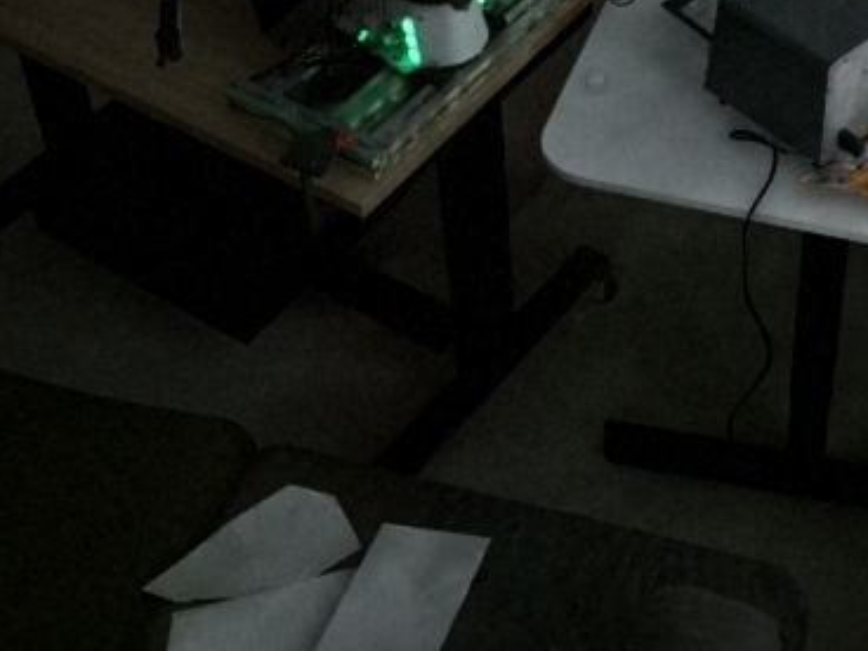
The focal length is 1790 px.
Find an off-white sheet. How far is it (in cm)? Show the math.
Pixel: (296, 553)
Edges: (192, 599), (339, 507)
Apparent span = sqrt((339 - 192)^2 + (599 - 507)^2) = 173 px
Real span ≈ 22.1 cm
Depth = focal length * real span / apparent span = 1790 * 22.1 / 173 = 228.7 cm
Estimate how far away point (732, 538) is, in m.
2.887
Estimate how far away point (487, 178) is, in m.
2.740
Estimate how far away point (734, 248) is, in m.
3.373
